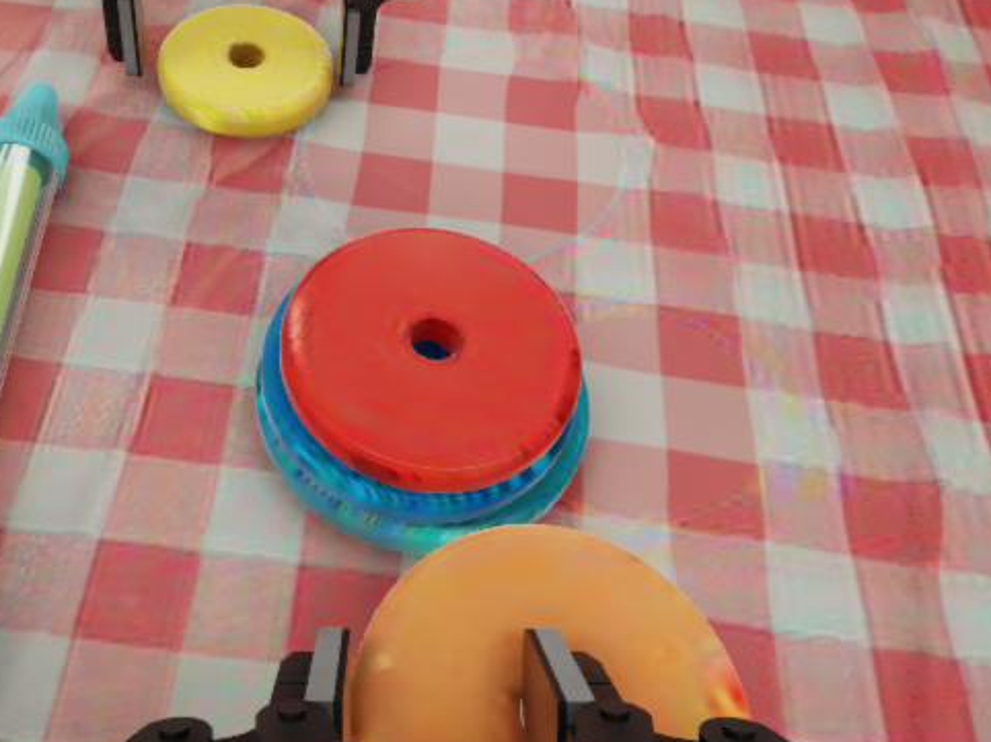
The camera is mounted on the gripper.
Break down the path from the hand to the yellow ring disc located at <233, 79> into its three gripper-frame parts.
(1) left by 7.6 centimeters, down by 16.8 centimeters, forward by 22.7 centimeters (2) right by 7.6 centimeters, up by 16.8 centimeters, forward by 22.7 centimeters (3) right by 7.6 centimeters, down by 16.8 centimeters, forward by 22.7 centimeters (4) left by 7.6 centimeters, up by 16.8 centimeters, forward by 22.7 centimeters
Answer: 4
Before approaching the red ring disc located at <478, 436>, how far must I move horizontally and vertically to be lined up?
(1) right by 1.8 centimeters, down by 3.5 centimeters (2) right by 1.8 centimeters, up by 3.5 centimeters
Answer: 2
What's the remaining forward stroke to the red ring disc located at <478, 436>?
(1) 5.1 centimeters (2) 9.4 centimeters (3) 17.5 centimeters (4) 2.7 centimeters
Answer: 2
